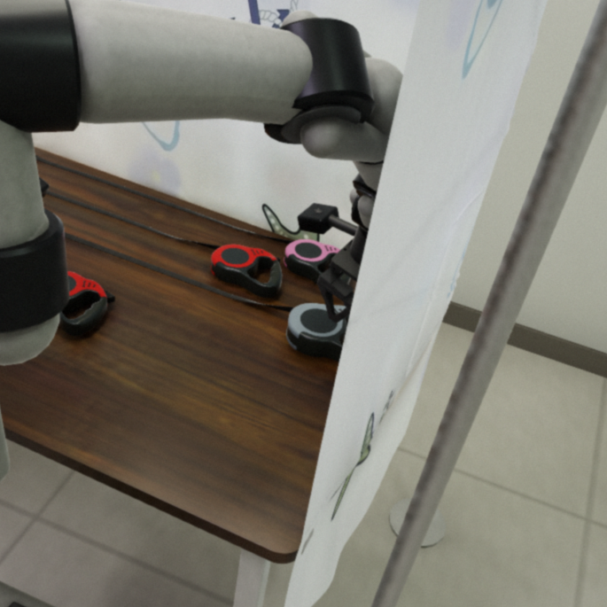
What's the camera depth reading for the white printed curtain near (484,73)?
Options: 1.17 metres | 0.77 metres | 0.50 metres | 1.79 metres
Answer: 0.77 metres
What's the camera depth reading for the surface at (494,575)?
Options: 2.65 metres | 1.75 metres
Answer: 1.75 metres
What's the camera depth reading for the red retractable leash near (242,273)?
Options: 0.26 metres | 0.12 metres | 1.24 metres | 0.57 metres
Answer: 1.24 metres
What's the camera depth reading for the surface at (83,565)?
Options: 0.28 metres | 0.50 metres | 1.63 metres | 0.90 metres
Answer: 1.63 metres
What's the camera depth reading for the surface at (465,58)?
Options: 0.67 metres | 0.32 metres
Answer: 0.67 metres
What's the camera depth reading for the surface at (321,497)?
Options: 0.86 metres | 1.85 metres
Answer: 0.86 metres
How far away from the viewer does the surface at (72,73) sit?
Options: 1.03 metres | 0.48 metres | 2.20 metres
Answer: 0.48 metres
The surface at (268,171) and the surface at (486,424): which is further from the camera?
Options: the surface at (268,171) | the surface at (486,424)
Answer: the surface at (486,424)
